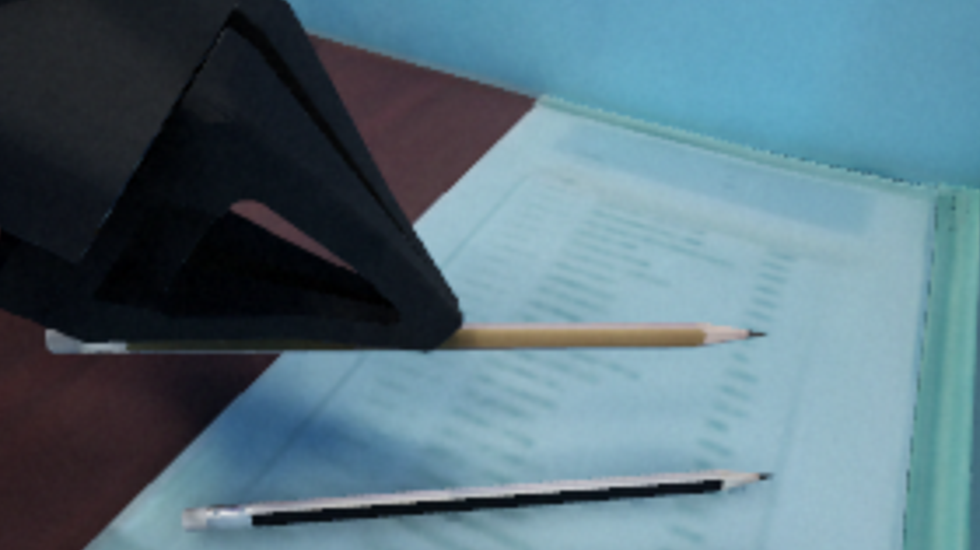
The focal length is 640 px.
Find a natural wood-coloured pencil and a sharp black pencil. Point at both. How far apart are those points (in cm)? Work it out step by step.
Natural wood-coloured pencil: pixel (628, 331), depth ≈ 16.7 cm
Sharp black pencil: pixel (250, 513), depth ≈ 17.8 cm
Difference in the image plane ≈ 11.5 cm
Depth difference = 17.8 − 16.7 = 1.1 cm
Distance = √(difference in the image plane² + depth difference²) = √(11.5² + 1.1²) = 11.6 cm
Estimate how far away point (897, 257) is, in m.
0.282
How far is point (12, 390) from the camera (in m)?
0.213
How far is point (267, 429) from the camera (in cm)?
20.5
